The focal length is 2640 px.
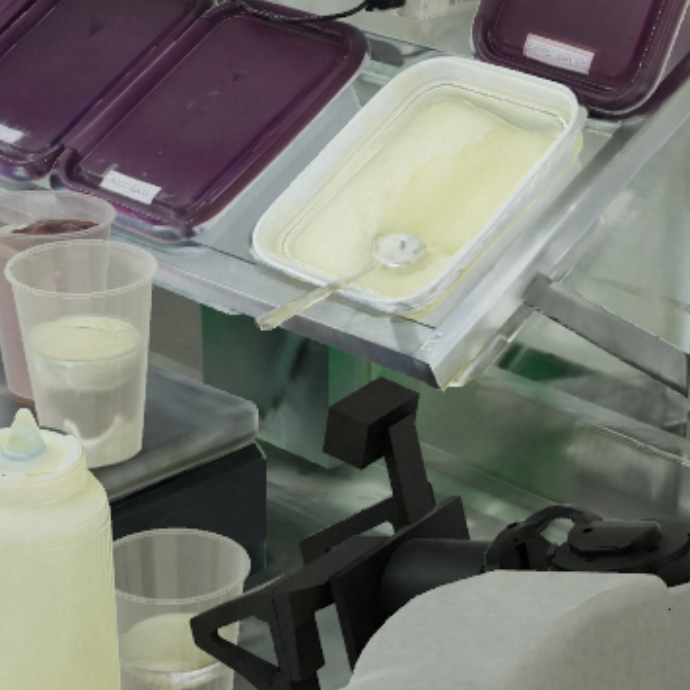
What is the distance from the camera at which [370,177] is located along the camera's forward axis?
1479 mm

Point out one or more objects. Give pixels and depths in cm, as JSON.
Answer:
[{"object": "pale yellow squeeze bottle", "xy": [12, 638], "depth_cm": 121.2}, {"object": "purple lid", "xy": [586, 28], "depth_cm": 144.7}]

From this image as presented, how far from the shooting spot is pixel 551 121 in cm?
145.4

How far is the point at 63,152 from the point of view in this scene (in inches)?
61.89

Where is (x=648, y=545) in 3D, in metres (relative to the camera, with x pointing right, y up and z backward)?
(0.131, -0.087, -1.145)

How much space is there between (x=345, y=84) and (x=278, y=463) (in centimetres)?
28.0

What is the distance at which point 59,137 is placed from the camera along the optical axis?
1.59 metres

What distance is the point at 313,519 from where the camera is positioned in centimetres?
161.3

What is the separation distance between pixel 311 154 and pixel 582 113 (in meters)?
0.19

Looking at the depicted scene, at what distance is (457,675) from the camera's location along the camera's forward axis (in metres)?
1.02

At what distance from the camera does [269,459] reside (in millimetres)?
1693

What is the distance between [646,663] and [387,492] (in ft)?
1.88

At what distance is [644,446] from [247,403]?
242mm

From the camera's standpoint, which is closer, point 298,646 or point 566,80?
point 298,646

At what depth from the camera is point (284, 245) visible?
1.46 meters

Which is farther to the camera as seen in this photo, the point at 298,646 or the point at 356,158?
the point at 356,158

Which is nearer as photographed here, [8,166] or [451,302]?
[451,302]

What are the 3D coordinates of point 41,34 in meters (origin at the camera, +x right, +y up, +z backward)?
(-0.191, 0.196, -1.672)
